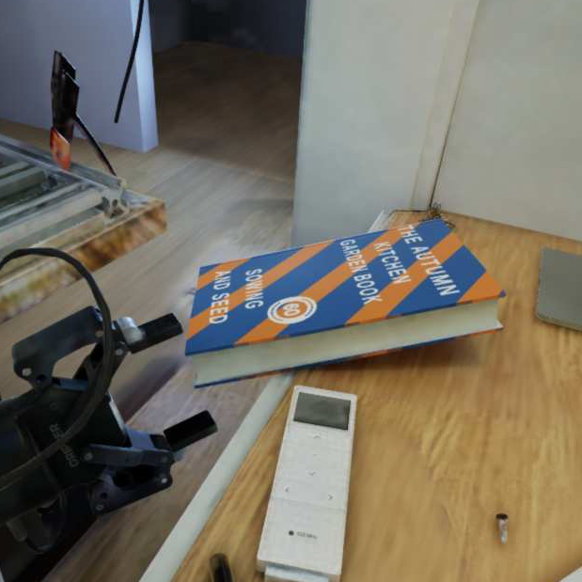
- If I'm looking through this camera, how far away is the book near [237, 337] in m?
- ~0.409m
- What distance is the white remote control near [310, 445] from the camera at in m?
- ~0.343m
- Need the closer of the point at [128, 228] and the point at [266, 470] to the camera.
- the point at [266, 470]
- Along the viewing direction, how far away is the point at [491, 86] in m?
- ~0.572m
